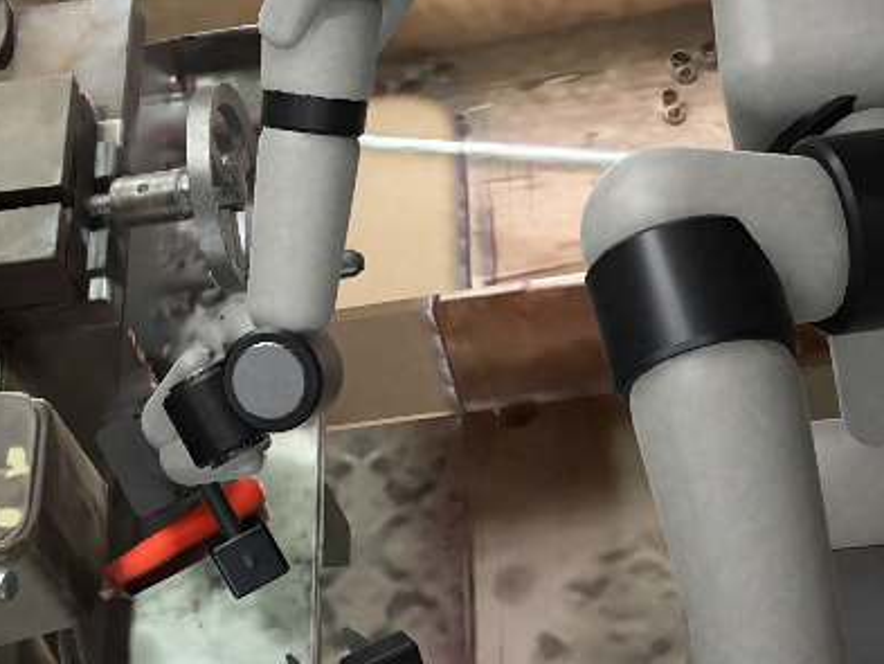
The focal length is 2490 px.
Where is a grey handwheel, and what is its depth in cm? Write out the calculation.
Location: (219, 196)
Opposite edges: (210, 272), (224, 81)
Apparent size = √((224 - 210)² + (272 - 81)²) = 192 px
True size ≈ 12.8 cm
Depth = focal length · true size / apparent size = 2490 · 12.8 / 192 = 166.0 cm
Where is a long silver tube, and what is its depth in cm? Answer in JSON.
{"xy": [381, 142], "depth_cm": 262.7}
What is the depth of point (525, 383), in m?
2.39
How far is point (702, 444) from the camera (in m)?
1.11
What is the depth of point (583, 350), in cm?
234.0
